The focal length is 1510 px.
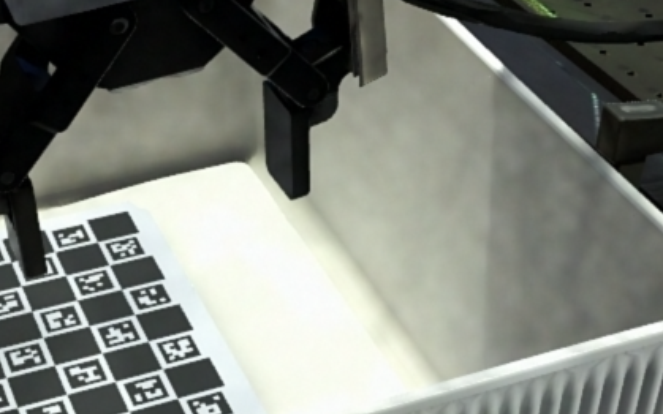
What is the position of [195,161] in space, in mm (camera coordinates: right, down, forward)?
(-68, -22, 750)

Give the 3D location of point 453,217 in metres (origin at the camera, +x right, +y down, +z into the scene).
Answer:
(0.045, 0.004, 0.561)

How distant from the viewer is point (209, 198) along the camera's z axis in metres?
0.722

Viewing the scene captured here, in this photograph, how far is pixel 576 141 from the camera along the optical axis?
0.467m

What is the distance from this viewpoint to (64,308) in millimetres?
651

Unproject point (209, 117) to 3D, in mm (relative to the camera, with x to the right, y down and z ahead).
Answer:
(-60, -44, 744)

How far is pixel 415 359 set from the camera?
0.617 metres

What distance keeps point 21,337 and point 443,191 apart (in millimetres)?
196

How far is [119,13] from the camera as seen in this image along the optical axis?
41.9 cm

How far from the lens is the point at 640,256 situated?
441 millimetres

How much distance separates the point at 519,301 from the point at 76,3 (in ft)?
0.809

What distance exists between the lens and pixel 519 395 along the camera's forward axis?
381 millimetres

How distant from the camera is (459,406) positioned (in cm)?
37.5

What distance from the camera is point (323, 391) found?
2.003 feet
